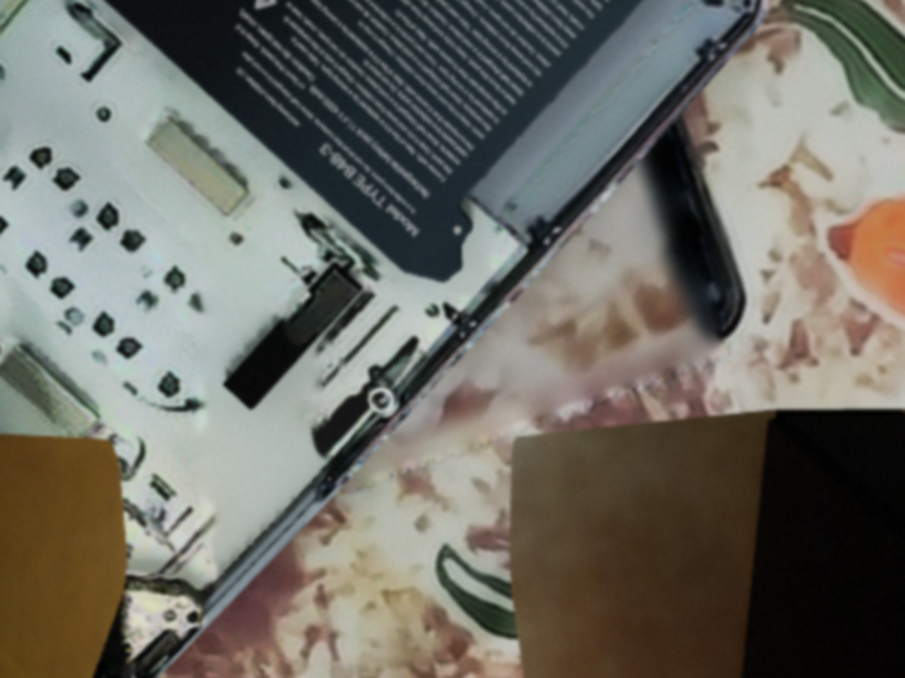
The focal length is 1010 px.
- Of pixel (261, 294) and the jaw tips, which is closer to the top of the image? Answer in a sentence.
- Pixel (261, 294) is nearer the top of the image than the jaw tips.
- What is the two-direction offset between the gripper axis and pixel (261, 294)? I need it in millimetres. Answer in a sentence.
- Aligning the claw with pixel (261, 294) in gripper coordinates takes 26 millimeters to the left and 11 millimeters down.
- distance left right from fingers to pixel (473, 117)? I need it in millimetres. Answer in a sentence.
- The side offset from the fingertips to pixel (473, 117) works out to 20 millimeters to the right.
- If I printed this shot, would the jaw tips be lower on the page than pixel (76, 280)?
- Yes.
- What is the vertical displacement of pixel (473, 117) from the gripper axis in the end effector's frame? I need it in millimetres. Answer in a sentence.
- In the eye-in-hand camera, the up/down gap between the gripper's aim and pixel (473, 117) is 27 millimeters up.
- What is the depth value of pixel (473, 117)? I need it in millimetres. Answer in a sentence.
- Looking through the camera, pixel (473, 117) is about 210 millimeters away.
